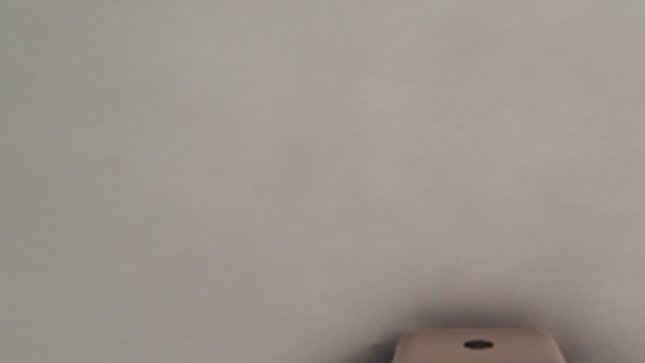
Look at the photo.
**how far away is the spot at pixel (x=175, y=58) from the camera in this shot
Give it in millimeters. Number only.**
141

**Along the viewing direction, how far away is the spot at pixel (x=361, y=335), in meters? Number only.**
0.137

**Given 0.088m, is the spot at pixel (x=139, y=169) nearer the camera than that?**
No.

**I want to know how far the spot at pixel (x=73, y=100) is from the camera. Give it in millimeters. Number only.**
145

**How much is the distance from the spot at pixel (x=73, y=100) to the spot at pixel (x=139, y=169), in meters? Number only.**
0.017

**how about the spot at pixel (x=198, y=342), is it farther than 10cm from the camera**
Yes.

